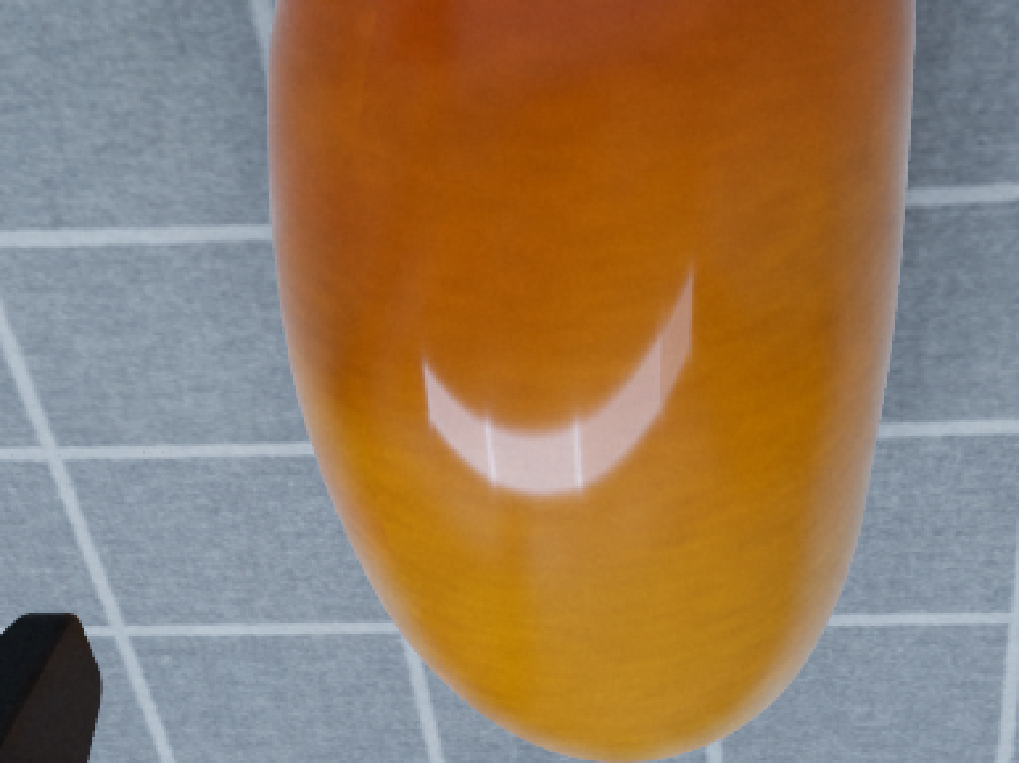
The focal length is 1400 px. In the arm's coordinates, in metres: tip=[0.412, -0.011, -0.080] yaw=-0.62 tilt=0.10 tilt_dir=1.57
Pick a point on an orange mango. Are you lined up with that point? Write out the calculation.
Orange mango: at (658, 363)
Going straight down, the gripper lands at: (591, 561)
Error right in the image ~ 0.006 m
Error up in the image ~ 0.020 m
Image right, in the arm's axes = (cos(yaw), sin(yaw)) = (cos(-0.62), sin(-0.62)) = (0.814, -0.581)
Image up, in the arm's axes = (-sin(yaw), cos(yaw)) = (0.581, 0.814)
Move = error right * image right + error up * image up = 0.006 * (0.814, -0.581) + 0.020 * (0.581, 0.814) = (0.017, 0.013) m
Target = tip + move = (0.412, -0.011) + (0.017, 0.013) = (0.429, 0.002) m
Distance to move = sqrt(0.017**2 + 0.013**2) = 0.021 m
Lined up (within 0.02 m)? 0.021 >= 0.02, so no
